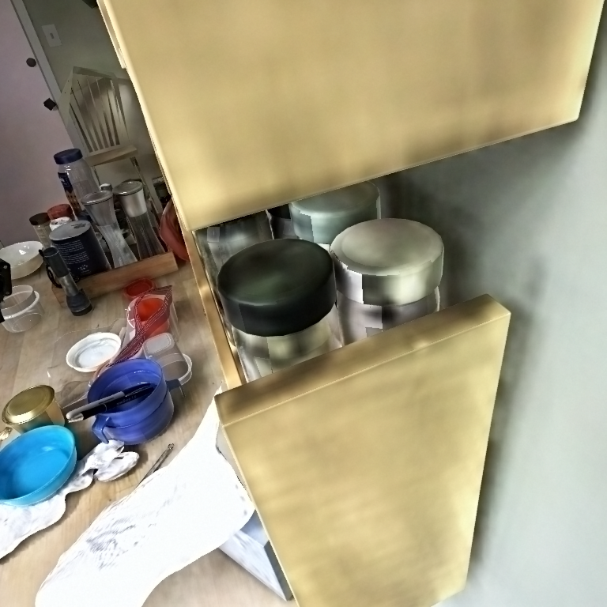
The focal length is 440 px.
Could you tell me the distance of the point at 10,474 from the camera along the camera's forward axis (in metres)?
0.621

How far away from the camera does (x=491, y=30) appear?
93 millimetres

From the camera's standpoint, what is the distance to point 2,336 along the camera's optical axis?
91.8cm

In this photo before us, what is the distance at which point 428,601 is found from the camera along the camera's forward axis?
0.266 metres

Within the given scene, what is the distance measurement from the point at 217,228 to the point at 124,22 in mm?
149

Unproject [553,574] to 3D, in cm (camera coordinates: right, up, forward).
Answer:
(11.8, -12.7, 20.8)

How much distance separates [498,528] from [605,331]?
15.7 cm

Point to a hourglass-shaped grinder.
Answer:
(111,230)

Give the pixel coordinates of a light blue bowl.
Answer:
(47,450)

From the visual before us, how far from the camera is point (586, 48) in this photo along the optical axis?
4.08 inches

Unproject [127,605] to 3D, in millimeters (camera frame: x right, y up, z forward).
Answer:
(-151, -260, 380)

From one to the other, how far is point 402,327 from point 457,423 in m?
0.052

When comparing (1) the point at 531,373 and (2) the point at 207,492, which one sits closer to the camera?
(1) the point at 531,373

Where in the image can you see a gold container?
[30, 405]

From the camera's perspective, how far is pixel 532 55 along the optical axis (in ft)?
0.326

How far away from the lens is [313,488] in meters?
0.156

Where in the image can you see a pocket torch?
(84,304)

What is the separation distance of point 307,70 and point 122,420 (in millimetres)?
615

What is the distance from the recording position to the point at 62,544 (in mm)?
542

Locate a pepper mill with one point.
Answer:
(146,249)

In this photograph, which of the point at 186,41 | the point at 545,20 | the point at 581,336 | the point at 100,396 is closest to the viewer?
the point at 186,41

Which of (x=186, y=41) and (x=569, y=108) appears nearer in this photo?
(x=186, y=41)
